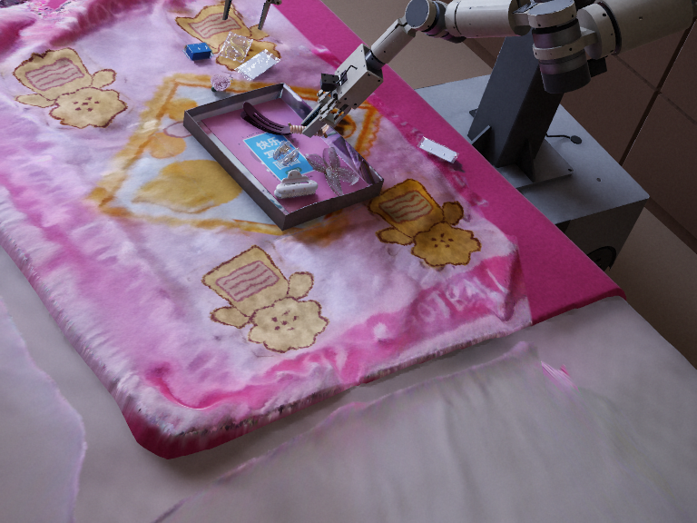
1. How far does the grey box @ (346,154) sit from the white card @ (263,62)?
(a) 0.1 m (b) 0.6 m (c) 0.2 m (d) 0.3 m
d
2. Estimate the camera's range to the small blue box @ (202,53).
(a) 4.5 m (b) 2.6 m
b
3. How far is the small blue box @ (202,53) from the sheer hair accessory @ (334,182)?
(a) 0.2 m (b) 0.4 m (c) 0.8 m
b
